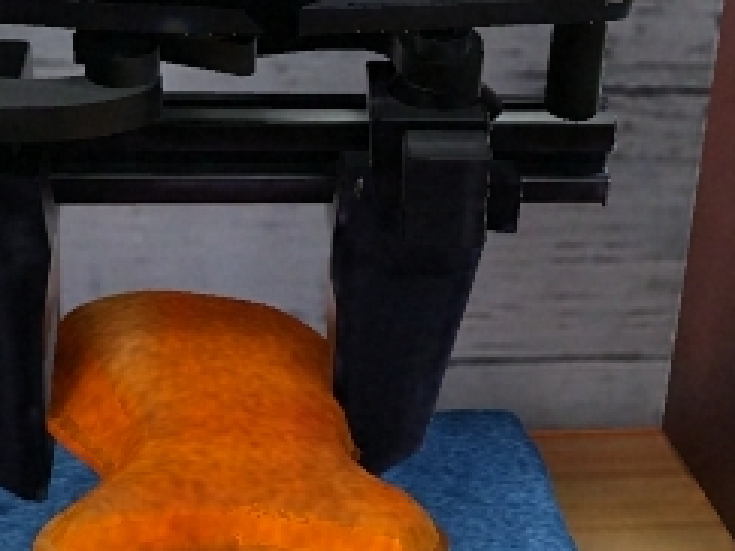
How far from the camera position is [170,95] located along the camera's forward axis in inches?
7.88

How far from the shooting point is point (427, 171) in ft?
0.625

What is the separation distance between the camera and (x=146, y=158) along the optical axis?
0.200m

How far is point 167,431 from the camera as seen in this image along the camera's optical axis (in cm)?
19.5

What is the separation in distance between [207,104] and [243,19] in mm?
21

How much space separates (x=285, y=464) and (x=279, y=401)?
0.014m

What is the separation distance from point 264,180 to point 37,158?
1.03 inches

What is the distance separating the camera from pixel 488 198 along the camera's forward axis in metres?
0.200

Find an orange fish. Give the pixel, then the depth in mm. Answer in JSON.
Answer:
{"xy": [167, 407], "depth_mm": 199}

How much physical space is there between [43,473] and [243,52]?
6.3 centimetres

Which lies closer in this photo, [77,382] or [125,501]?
[125,501]

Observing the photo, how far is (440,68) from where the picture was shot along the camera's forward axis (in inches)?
7.62

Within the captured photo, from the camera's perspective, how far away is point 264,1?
0.180 metres

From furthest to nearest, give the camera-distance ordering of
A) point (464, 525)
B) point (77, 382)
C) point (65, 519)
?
1. point (464, 525)
2. point (77, 382)
3. point (65, 519)

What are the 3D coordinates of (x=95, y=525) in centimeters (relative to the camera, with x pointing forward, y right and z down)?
(17.5, -2.8, 2.6)

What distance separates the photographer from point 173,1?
0.179 meters

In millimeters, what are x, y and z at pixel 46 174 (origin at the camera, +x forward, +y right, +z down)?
(196, -37, -12)

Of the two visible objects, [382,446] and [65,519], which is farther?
[382,446]
